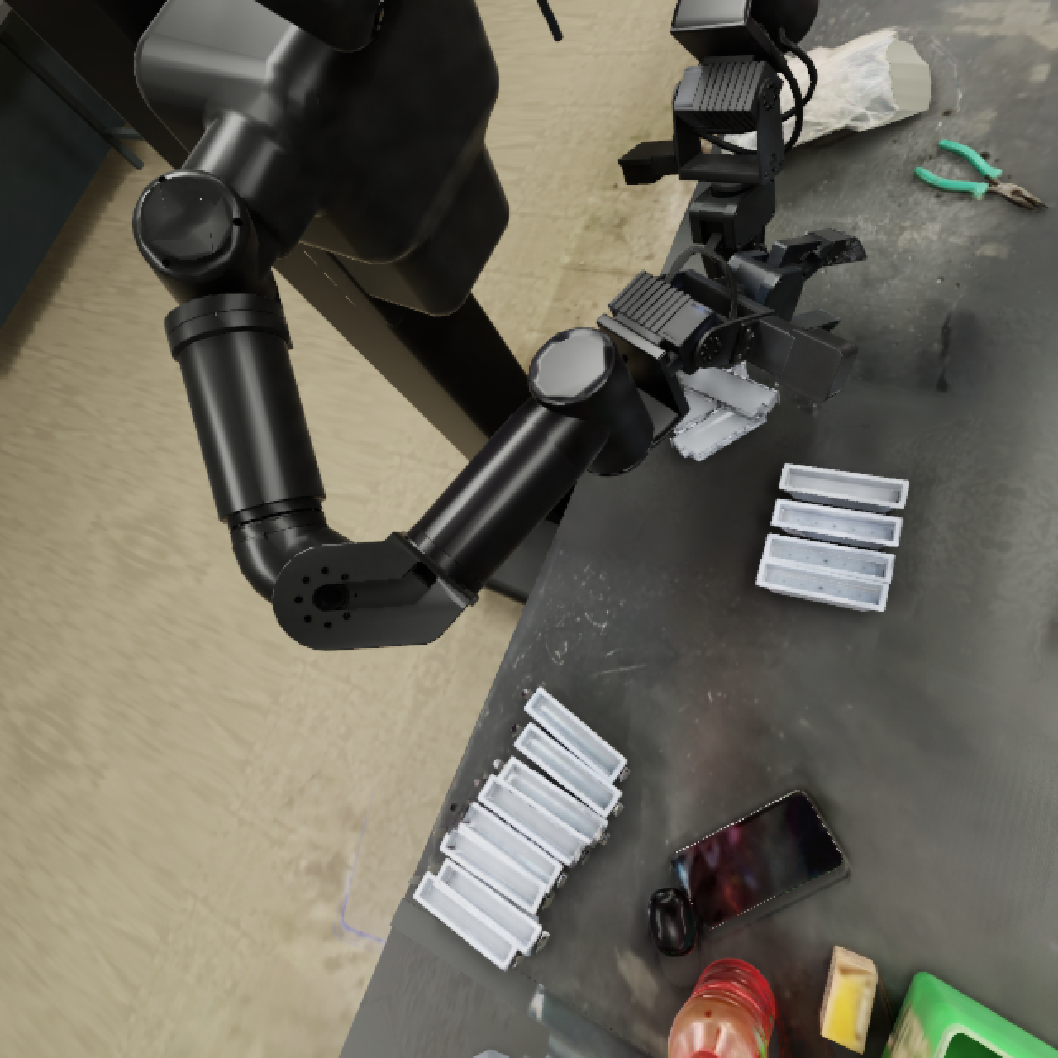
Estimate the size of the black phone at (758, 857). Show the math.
Physical size ≈ 16.6 cm
Edge pixels: (686, 894), (824, 825)
Apparent size = √((824 − 686)² + (894 − 825)²) = 154 px
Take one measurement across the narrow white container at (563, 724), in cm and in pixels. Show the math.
Physical size ≈ 15.6 cm
Edge pixels: (524, 689), (625, 778)
Apparent size = √((625 − 524)² + (778 − 689)²) = 135 px
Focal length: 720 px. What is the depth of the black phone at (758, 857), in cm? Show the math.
Depth = focal length × physical size / apparent size = 720 × 16.6 / 154 = 77.6 cm
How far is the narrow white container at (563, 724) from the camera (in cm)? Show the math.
Depth = focal length × physical size / apparent size = 720 × 15.6 / 135 = 83.2 cm
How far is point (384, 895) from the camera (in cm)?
186.4
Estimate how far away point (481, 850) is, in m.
0.855
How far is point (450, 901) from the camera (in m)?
0.848
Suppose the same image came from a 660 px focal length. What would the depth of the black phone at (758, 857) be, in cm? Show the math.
Depth = focal length × physical size / apparent size = 660 × 16.6 / 154 = 71.1 cm
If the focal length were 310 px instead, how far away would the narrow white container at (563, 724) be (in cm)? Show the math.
Depth = focal length × physical size / apparent size = 310 × 15.6 / 135 = 35.8 cm
